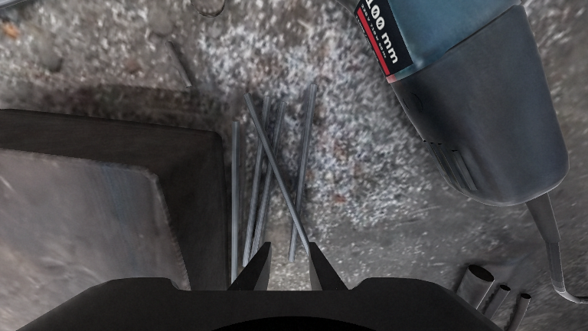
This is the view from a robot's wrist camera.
Input: From this vantage point, how far off is the dark power cord @ (553, 263) (meters)? Answer in JSON.
Output: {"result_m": 0.134}
Input: Tell me how far into the scene the spot at pixel (88, 249) sits, measured from the camera. In meters, please. Answer in JSON.
Output: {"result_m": 0.092}
Input: The short steel rod @ (312, 90) — depth (meters)? Answer in JSON.
Output: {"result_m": 0.133}
Input: The short steel rod @ (312, 90) to the dark power cord @ (553, 263), how far (meters)? Answer in JSON.
Output: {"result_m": 0.219}
Input: What's the camera depth reading for the spot at pixel (475, 118) (meters)? Answer in JSON.
Output: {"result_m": 0.086}
Input: If you measured straight from the spot at pixel (7, 170) to the spot at pixel (381, 118) with a ruler, what would you get (meters)? Answer in JSON.
Output: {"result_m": 0.202}
Input: i need the depth for the spot at pixel (109, 167)
In meters, please. Answer in JSON.
Output: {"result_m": 0.075}
Input: Any idea how far the spot at pixel (88, 249) is from the spot at pixel (38, 96) (meters)? Answer in JSON.
Output: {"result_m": 0.130}
